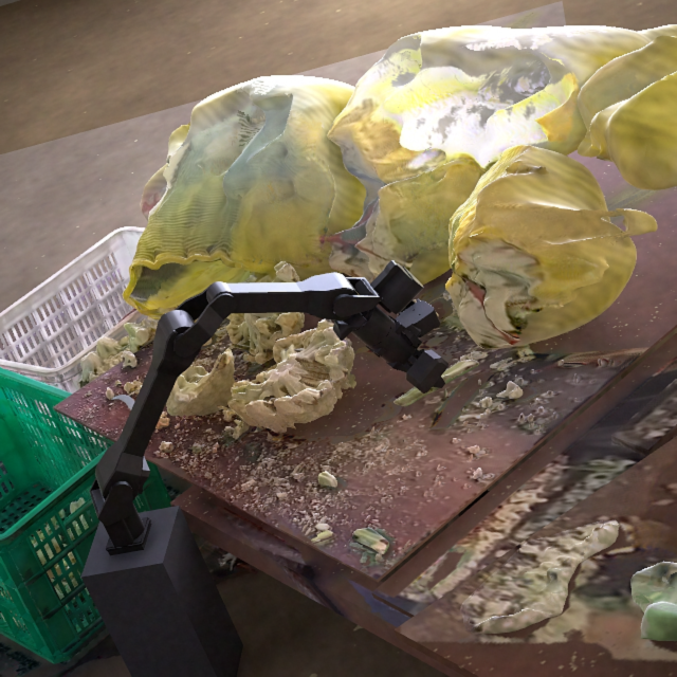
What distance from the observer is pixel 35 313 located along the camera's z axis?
12.260 ft

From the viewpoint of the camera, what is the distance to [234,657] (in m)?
2.987

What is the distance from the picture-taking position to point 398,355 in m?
2.807

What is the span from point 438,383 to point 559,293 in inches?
9.98

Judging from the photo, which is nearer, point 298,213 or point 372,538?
point 372,538

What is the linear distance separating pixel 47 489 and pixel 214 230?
71.3cm

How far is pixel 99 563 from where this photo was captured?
2.815 meters

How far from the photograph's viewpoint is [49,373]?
3384 millimetres

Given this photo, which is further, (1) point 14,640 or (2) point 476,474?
(1) point 14,640

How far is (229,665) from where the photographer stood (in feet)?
9.696

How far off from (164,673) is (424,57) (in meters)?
1.162

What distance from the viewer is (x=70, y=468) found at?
3461 millimetres

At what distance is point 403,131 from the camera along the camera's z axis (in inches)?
122.90

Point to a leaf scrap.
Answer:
[360, 534]

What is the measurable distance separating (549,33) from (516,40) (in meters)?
0.068

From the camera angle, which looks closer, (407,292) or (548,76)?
(407,292)

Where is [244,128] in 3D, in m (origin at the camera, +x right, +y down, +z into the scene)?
(-0.174, -0.391, 3.308)

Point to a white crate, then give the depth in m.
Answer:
(126, 241), 3.890 m

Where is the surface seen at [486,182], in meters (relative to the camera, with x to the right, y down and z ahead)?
(0.251, -0.266, 3.022)
